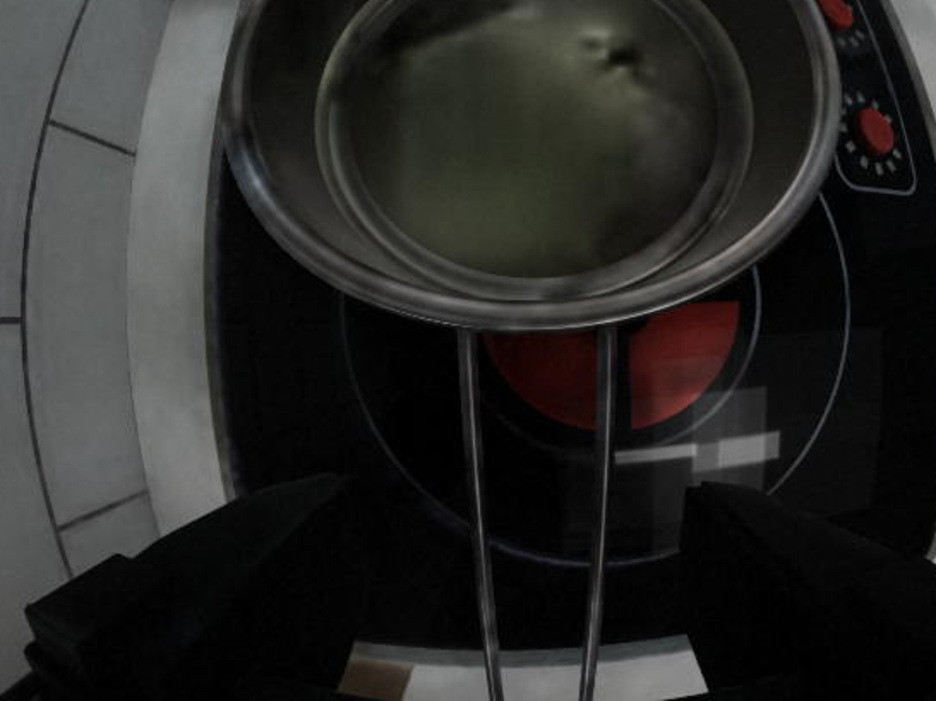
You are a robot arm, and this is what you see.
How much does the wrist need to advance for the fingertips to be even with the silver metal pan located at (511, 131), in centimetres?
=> 1.8 centimetres
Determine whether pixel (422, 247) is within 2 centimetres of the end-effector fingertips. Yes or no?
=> No
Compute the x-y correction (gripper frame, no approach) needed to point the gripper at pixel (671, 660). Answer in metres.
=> 0.039 metres right; 0.050 metres down
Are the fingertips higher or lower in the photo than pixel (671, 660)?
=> Higher
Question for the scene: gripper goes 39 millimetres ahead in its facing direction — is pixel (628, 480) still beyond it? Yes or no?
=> No
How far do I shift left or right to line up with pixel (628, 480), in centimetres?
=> 2.2 centimetres right
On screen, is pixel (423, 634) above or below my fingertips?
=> Below
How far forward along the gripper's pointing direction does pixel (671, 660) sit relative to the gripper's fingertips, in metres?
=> 0.020 metres
